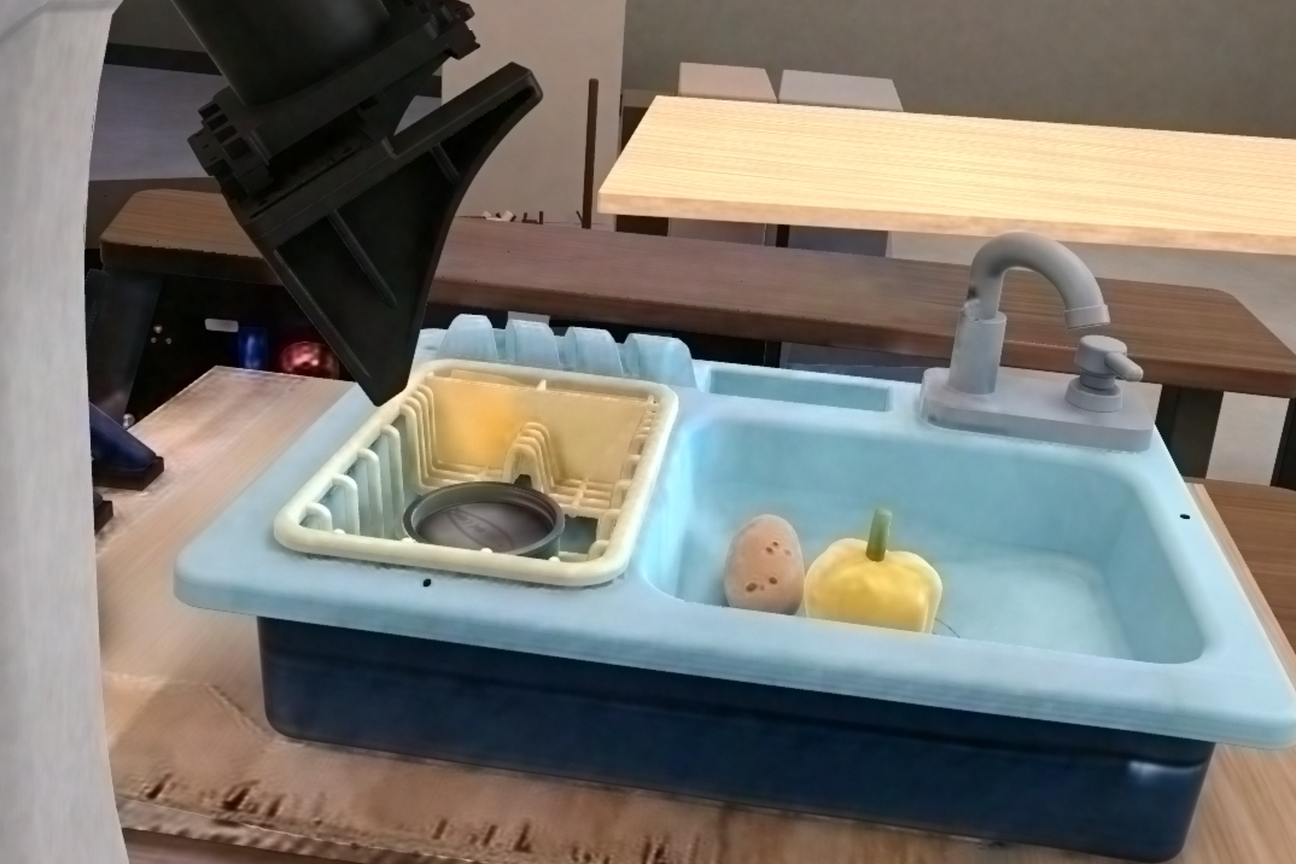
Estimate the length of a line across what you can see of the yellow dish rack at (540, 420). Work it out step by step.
True size: about 13.2 cm
Opposite edges: (338, 450), (652, 489)
Size in pixels = sqrt((652 - 338)^2 + (489 - 450)^2) = 316 px
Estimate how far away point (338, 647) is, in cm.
47.5
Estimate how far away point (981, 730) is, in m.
0.453
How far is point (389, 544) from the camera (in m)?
0.464
